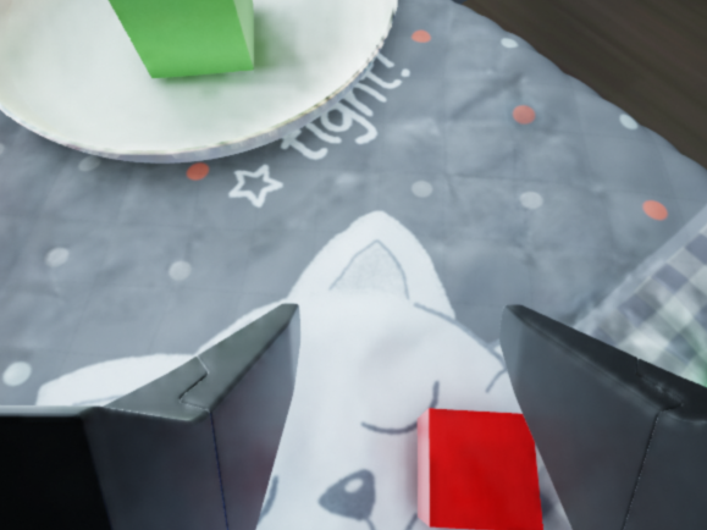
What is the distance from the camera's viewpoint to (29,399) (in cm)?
16.0

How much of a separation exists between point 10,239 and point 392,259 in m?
0.155

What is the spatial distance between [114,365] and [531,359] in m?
0.144

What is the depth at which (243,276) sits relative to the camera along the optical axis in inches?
7.01

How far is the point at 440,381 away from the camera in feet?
0.528

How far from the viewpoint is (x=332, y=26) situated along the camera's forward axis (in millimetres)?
232

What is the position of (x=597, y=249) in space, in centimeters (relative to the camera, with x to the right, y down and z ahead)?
(9.7, -0.6, 17.8)

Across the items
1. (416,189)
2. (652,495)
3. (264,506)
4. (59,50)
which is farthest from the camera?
(59,50)

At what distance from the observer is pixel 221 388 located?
66 mm

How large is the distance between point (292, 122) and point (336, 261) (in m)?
0.057

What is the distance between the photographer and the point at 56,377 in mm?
164

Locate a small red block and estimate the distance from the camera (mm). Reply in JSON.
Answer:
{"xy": [459, 469], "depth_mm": 123}

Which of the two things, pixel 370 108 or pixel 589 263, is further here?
pixel 370 108

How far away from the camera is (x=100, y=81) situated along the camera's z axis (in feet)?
0.719

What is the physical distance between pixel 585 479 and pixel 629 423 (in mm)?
18

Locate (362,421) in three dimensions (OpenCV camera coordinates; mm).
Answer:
(3, 53, 153)

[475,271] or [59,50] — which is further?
[59,50]

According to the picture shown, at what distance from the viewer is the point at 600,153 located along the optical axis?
19.7 centimetres
